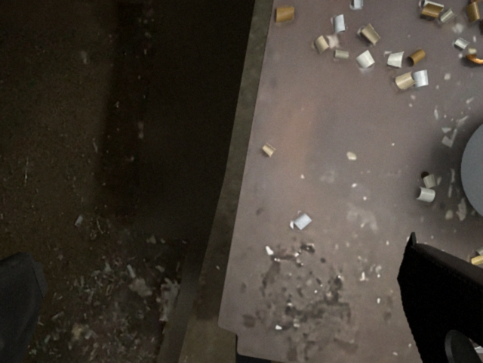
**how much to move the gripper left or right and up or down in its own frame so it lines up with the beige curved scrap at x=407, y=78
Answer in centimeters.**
Right by 18.5 cm, down by 1.7 cm.

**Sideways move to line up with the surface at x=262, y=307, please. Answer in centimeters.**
Right by 2.8 cm.

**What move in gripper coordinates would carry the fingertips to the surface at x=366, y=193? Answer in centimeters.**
Right by 14.2 cm, down by 13.1 cm, forward by 26.6 cm.

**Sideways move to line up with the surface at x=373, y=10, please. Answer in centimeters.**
Right by 14.7 cm.

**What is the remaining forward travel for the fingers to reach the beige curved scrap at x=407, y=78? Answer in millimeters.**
319 mm.

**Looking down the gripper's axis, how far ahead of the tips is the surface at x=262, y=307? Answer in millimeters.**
210 mm.

